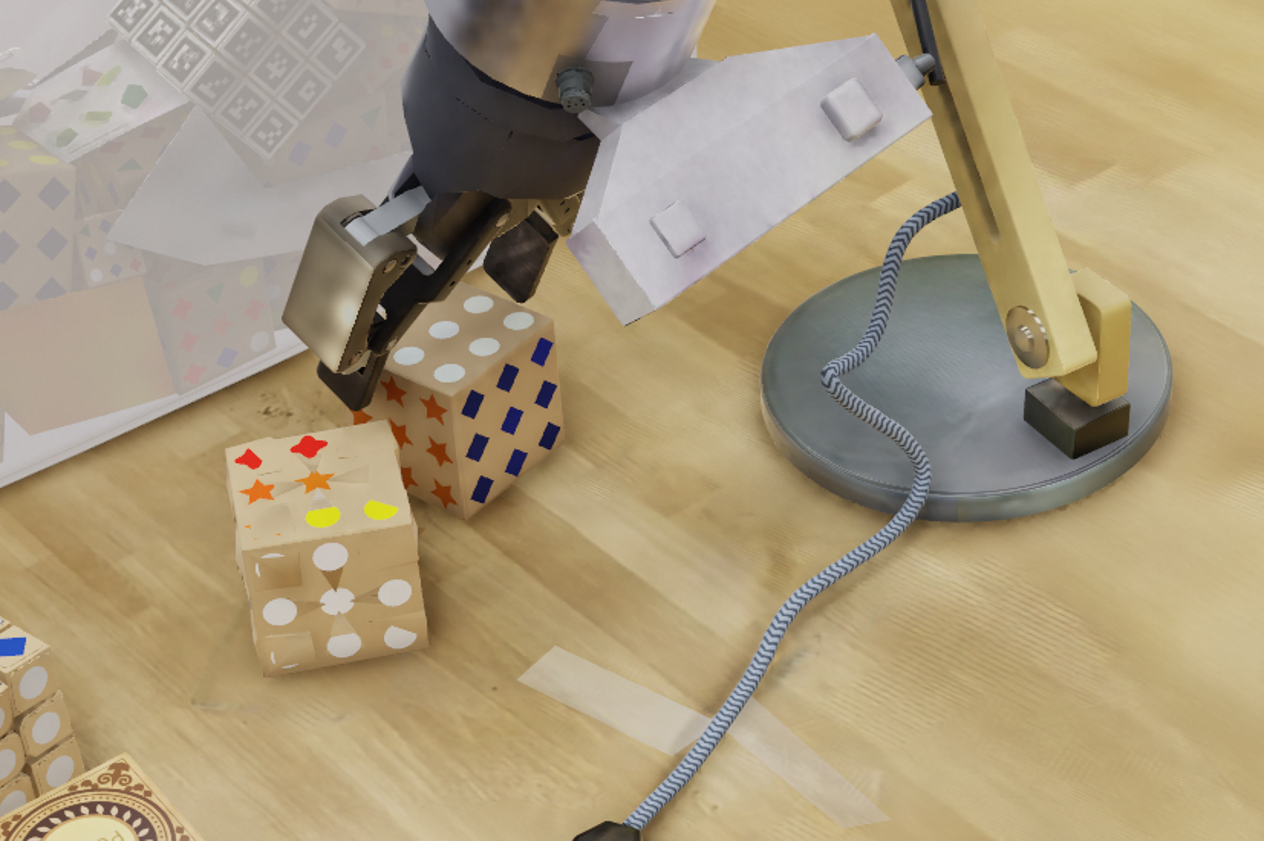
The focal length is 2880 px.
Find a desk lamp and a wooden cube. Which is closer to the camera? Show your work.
Desk lamp: pixel (964, 350), depth ≈ 104.1 cm
Wooden cube: pixel (337, 534), depth ≈ 92.1 cm
Compare the depths: 92.1 < 104.1
Closer: wooden cube
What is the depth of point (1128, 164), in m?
1.157
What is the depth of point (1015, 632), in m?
0.936
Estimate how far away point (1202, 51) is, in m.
1.223
